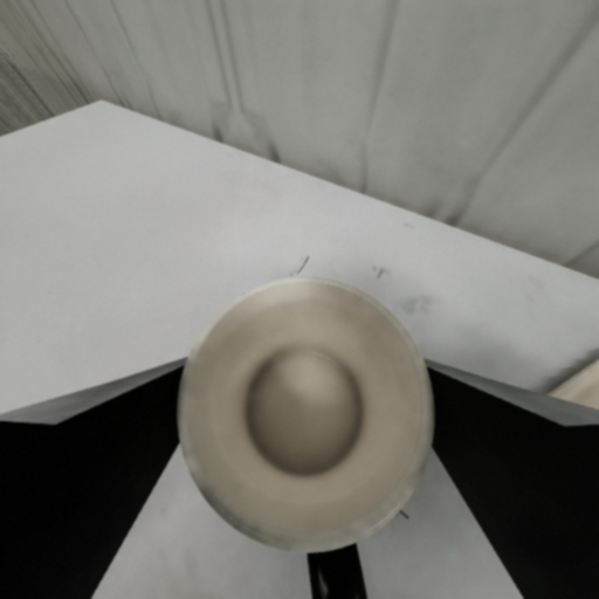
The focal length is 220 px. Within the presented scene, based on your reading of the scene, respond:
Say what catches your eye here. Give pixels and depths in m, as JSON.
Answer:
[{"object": "cream mug", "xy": [335, 459], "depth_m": 0.110}]

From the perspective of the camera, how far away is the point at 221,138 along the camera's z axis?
0.311m

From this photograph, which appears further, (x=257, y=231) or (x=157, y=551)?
(x=257, y=231)

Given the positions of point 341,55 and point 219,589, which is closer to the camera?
point 219,589

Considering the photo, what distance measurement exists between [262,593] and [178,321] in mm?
155

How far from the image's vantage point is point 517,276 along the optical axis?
18.5 cm

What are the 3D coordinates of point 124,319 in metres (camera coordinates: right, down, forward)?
(-0.135, 0.016, 0.166)

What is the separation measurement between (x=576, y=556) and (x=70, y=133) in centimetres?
55.7

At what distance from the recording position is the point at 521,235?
0.650 ft

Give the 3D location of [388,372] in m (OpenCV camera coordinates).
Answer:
(0.035, 0.029, 0.085)

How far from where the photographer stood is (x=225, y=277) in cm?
18.6

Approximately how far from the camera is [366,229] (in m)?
0.215

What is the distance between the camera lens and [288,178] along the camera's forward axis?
0.260m

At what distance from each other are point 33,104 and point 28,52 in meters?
0.278

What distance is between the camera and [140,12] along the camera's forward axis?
23.8 centimetres

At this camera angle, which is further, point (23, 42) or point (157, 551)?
point (23, 42)

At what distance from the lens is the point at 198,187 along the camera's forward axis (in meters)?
0.251

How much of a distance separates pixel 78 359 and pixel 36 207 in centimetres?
21.0
